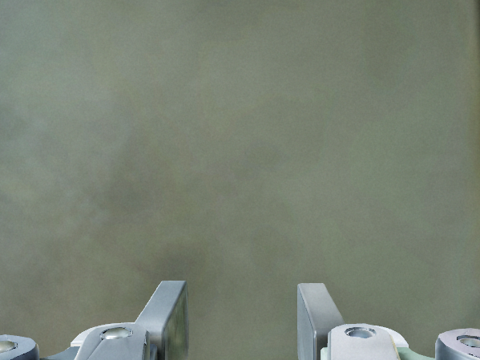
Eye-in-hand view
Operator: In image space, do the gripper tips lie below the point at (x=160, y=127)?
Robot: Yes.
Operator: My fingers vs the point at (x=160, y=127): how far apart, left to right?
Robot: Left by 33 mm.
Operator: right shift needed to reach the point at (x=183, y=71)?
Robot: No.
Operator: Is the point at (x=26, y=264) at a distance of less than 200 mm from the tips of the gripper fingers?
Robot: Yes.
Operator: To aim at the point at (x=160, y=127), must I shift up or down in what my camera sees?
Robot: Up.
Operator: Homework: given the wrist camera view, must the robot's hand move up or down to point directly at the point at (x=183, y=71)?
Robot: Up.
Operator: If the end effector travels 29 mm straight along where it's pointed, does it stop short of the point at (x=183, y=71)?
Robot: Yes.
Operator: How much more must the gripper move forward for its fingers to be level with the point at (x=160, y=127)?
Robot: 61 mm.
